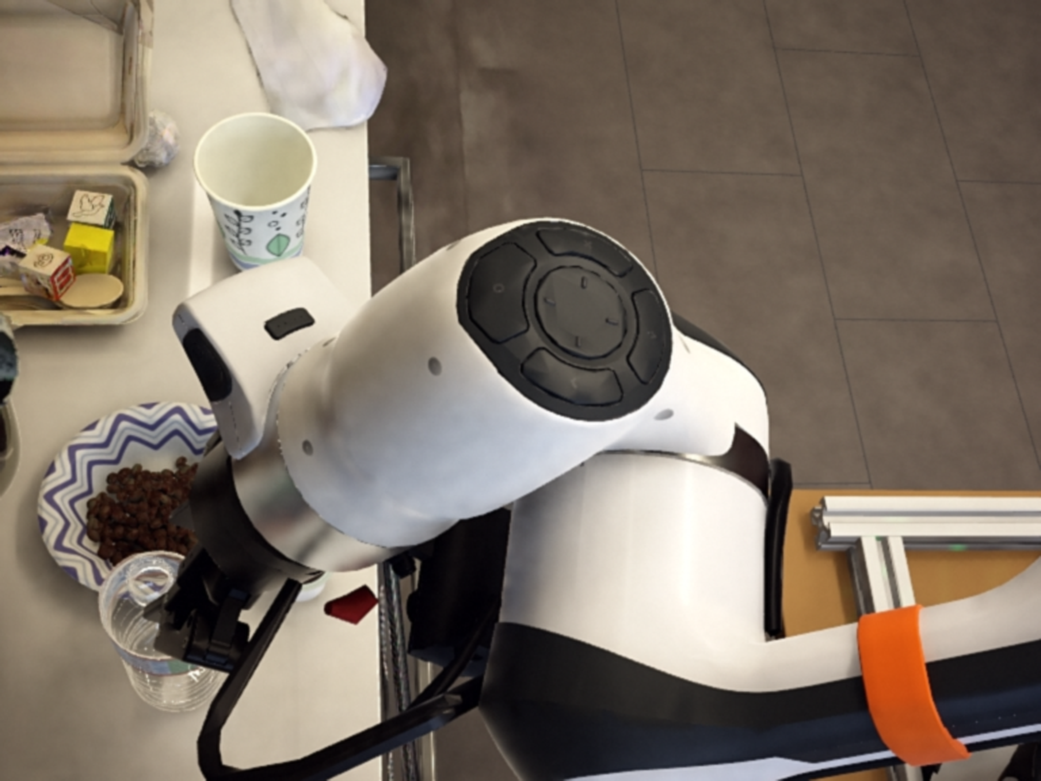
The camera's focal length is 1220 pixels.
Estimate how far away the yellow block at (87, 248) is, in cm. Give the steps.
Physical size ≈ 3.7 cm
Endpoints: (82, 273), (92, 226)
Size in pixels = sqrt((92 - 82)^2 + (273 - 226)^2) = 48 px
Distance from the camera = focal length * physical size / size in pixels = 1220 * 3.7 / 48 = 94.0 cm
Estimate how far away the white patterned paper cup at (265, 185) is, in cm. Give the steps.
Physical size ≈ 8.2 cm
Endpoints: (210, 204), (315, 169)
Size in pixels = sqrt((315 - 210)^2 + (204 - 169)^2) = 111 px
Distance from the camera = focal length * physical size / size in pixels = 1220 * 8.2 / 111 = 90.1 cm
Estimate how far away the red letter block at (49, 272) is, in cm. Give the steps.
Physical size ≈ 4.2 cm
Endpoints: (19, 263), (74, 281)
Size in pixels = sqrt((74 - 19)^2 + (281 - 263)^2) = 58 px
Distance from the camera = focal length * physical size / size in pixels = 1220 * 4.2 / 58 = 88.3 cm
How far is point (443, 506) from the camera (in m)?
0.412
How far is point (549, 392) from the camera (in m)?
0.361
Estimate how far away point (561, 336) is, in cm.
36.8
